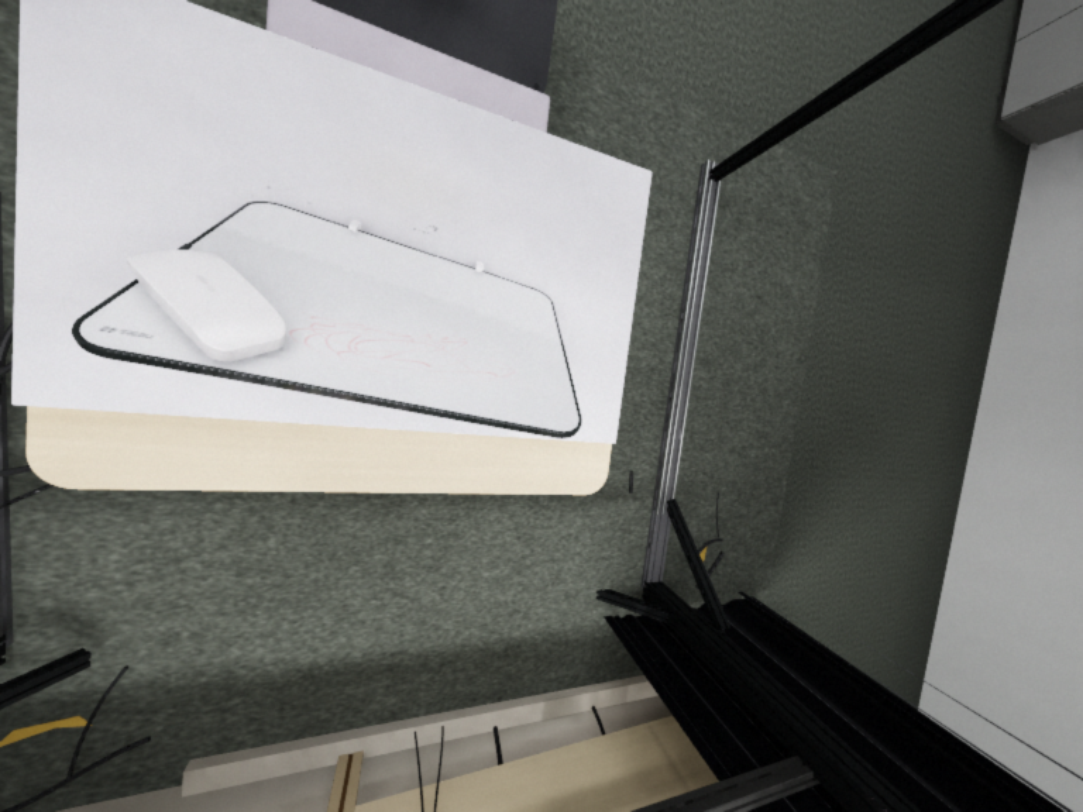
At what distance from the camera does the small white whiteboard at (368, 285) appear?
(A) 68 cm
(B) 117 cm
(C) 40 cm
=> C
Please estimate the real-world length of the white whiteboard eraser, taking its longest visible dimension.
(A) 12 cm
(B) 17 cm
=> A
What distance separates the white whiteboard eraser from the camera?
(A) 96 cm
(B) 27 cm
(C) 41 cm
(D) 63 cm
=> B
